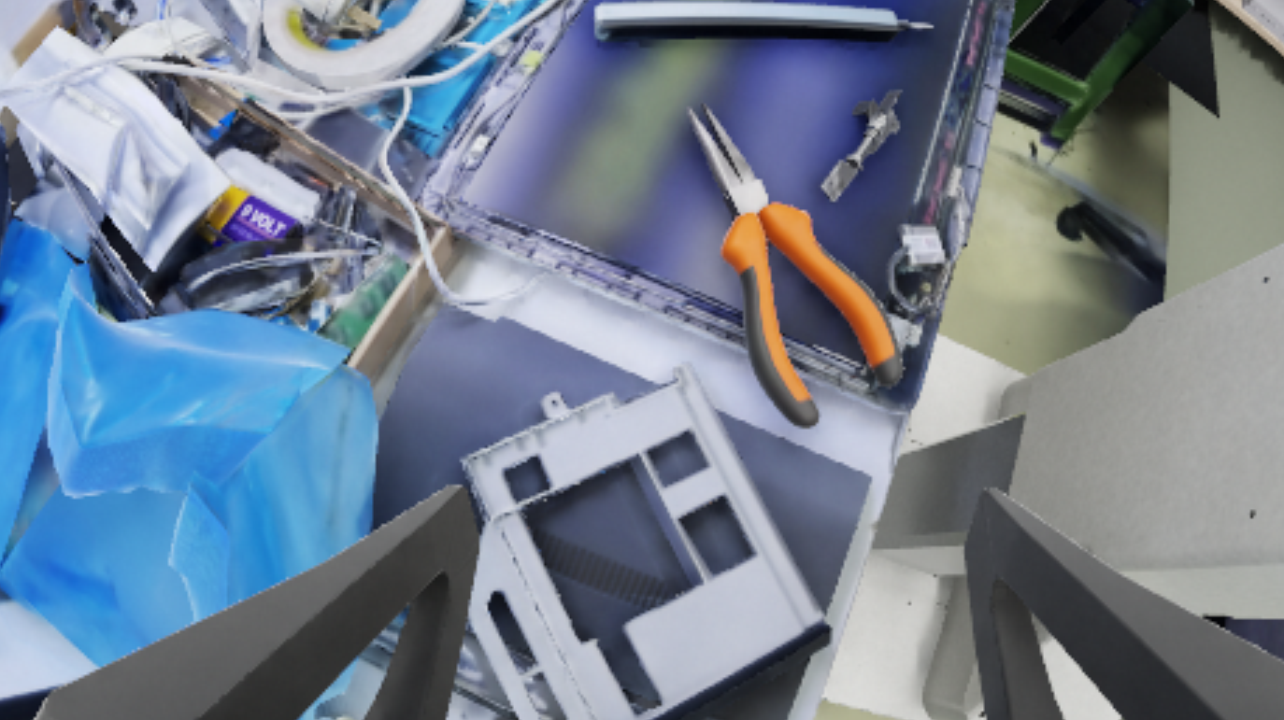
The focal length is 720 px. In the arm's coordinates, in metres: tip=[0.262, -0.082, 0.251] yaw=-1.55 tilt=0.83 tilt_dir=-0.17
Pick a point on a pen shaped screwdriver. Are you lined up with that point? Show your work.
Pen shaped screwdriver: pixel (758, 26)
Going straight down, the gripper lands at: (631, 540)
Offset right in the picture ≈ 0.044 m
Offset up in the picture ≈ 0.268 m
Picture right, in the arm's axes = (cos(yaw), sin(yaw)) = (cos(-1.55), sin(-1.55)) = (0.021, -1.000)
Picture up, in the arm's axes = (-sin(yaw), cos(yaw)) = (1.000, 0.021)
Move = offset right × picture right + offset up × picture up = 0.044 × (0.021, -1.000) + 0.268 × (1.000, 0.021) = (0.269, -0.038) m
Target = tip + move = (0.262, -0.082) + (0.269, -0.038) = (0.531, -0.120) m
Distance to move = √(0.269² + (-0.038)²) = 0.272 m
Lined up (within 0.02 m)? 0.272 ≥ 0.02, so no
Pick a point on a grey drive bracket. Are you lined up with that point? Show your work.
Grey drive bracket: pixel (755, 617)
Going straight down, the gripper lands at: (631, 540)
Offset right in the picture ≈ 0.052 m
Offset up in the picture ≈ -0.031 m
Picture right, in the arm's axes = (cos(yaw), sin(yaw)) = (cos(-1.55), sin(-1.55)) = (0.021, -1.000)
Picture up, in the arm's axes = (-sin(yaw), cos(yaw)) = (1.000, 0.021)
Move = offset right × picture right + offset up × picture up = 0.052 × (0.021, -1.000) + (-0.031) × (1.000, 0.021) = (-0.030, -0.053) m
Target = tip + move = (0.262, -0.082) + (-0.030, -0.053) = (0.232, -0.135) m
Distance to move = √((-0.030)² + (-0.053)²) = 0.061 m
Lined up (within 0.02 m)? 0.061 ≥ 0.02, so no
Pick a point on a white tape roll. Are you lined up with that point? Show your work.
White tape roll: pixel (438, 7)
Going straight down, the gripper lands at: (631, 540)
Offset right in the picture ≈ -0.129 m
Offset up in the picture ≈ 0.260 m
Picture right, in the arm's axes = (cos(yaw), sin(yaw)) = (cos(-1.55), sin(-1.55)) = (0.021, -1.000)
Picture up, in the arm's axes = (-sin(yaw), cos(yaw)) = (1.000, 0.021)
Move = offset right × picture right + offset up × picture up = -0.129 × (0.021, -1.000) + 0.260 × (1.000, 0.021) = (0.257, 0.134) m
Target = tip + move = (0.262, -0.082) + (0.257, 0.134) = (0.519, 0.052) m
Distance to move = √(0.257² + 0.134²) = 0.290 m
Lined up (within 0.02 m)? 0.290 ≥ 0.02, so no
